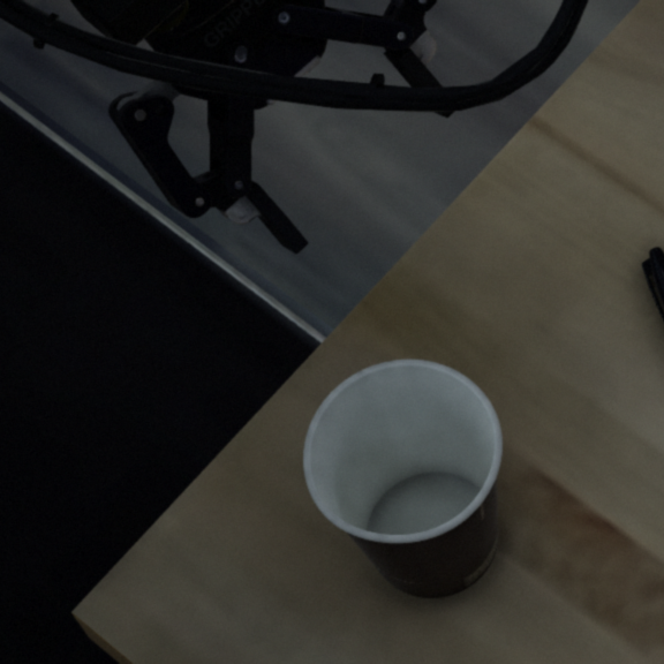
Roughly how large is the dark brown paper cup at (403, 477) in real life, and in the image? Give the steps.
True span: about 8.6 cm
Opposite edges: (304, 472), (496, 482)
Span in the image = sqrt((496 - 304)^2 + (482 - 472)^2) = 192 px
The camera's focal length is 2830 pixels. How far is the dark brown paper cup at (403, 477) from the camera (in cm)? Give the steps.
Distance = focal length * true span / span in the image = 2830 * 8.6 / 192 = 126.8 cm
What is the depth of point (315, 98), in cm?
107.1
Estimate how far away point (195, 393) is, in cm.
238.0
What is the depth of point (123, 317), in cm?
242.1
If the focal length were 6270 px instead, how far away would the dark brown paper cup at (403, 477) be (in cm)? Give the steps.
Distance = focal length * true span / span in the image = 6270 * 8.6 / 192 = 280.8 cm
